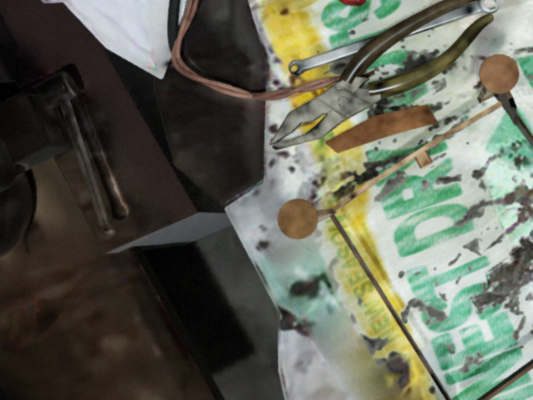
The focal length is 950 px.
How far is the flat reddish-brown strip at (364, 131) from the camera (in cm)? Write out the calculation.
Real size ≈ 9.7 cm
Endpoints: (325, 144), (431, 111)
Size in pixels = √((431 − 325)² + (144 − 111)²) = 111 px
Depth = focal length × real size / size in pixels = 950 × 9.7 / 111 = 83.0 cm
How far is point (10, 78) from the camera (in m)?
0.896
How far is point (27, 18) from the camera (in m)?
0.902
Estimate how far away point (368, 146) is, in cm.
83.3
